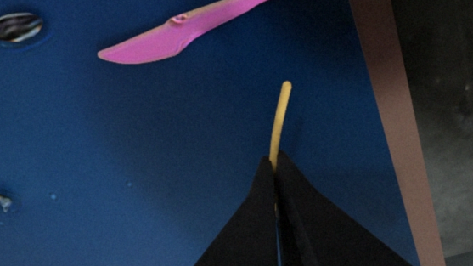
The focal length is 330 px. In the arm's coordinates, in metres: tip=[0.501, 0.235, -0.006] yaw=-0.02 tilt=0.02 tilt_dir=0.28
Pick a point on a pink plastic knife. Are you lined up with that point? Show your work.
Pink plastic knife: pixel (163, 38)
Going straight down, the gripper lands at: (267, 121)
Error right in the picture ≈ -0.043 m
Error up in the picture ≈ 0.041 m
Picture right, in the arm's axes = (cos(yaw), sin(yaw)) = (cos(-0.02), sin(-0.02)) = (1.000, -0.020)
Picture up, in the arm's axes = (-sin(yaw), cos(yaw)) = (0.020, 1.000)
Move = error right × picture right + error up × picture up = -0.043 × (1.000, -0.020) + 0.041 × (0.020, 1.000) = (-0.042, 0.042) m
New position = tip + move = (0.501, 0.235) + (-0.042, 0.042) = (0.459, 0.277) m
Distance to move = √((-0.042)² + 0.042²) = 0.059 m
Lined up (within 0.02 m)? 0.059 ≥ 0.02, so no
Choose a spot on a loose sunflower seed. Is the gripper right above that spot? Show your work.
Loose sunflower seed: pixel (25, 27)
Going straight down, the gripper lands at: (267, 121)
Error right in the picture ≈ -0.095 m
Error up in the picture ≈ 0.047 m
Picture right, in the arm's axes = (cos(yaw), sin(yaw)) = (cos(-0.02), sin(-0.02)) = (1.000, -0.020)
Picture up, in the arm's axes = (-sin(yaw), cos(yaw)) = (0.020, 1.000)
Move = error right × picture right + error up × picture up = -0.095 × (1.000, -0.020) + 0.047 × (0.020, 1.000) = (-0.094, 0.049) m
New position = tip + move = (0.501, 0.235) + (-0.094, 0.049) = (0.407, 0.284) m
Distance to move = √((-0.094)² + 0.049²) = 0.106 m
Lined up (within 0.02 m)? 0.106 ≥ 0.02, so no
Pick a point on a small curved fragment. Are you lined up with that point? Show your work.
Small curved fragment: pixel (7, 200)
Going straight down, the gripper lands at: (267, 121)
Error right in the picture ≈ -0.134 m
Error up in the picture ≈ -0.045 m
Picture right, in the arm's axes = (cos(yaw), sin(yaw)) = (cos(-0.02), sin(-0.02)) = (1.000, -0.020)
Picture up, in the arm's axes = (-sin(yaw), cos(yaw)) = (0.020, 1.000)
Move = error right × picture right + error up × picture up = -0.134 × (1.000, -0.020) + (-0.045) × (0.020, 1.000) = (-0.135, -0.042) m
New position = tip + move = (0.501, 0.235) + (-0.135, -0.042) = (0.366, 0.193) m
Distance to move = √((-0.135)² + (-0.042)²) = 0.141 m
Lined up (within 0.02 m)? 0.141 ≥ 0.02, so no
